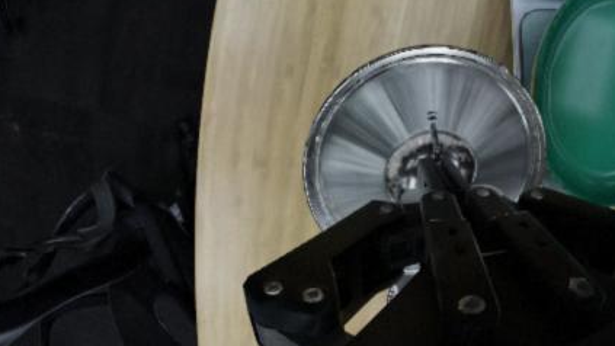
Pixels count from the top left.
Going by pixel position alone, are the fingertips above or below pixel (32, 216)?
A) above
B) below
A
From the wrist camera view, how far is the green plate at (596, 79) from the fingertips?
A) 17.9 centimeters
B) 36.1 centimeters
A
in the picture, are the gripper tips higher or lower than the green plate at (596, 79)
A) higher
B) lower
B
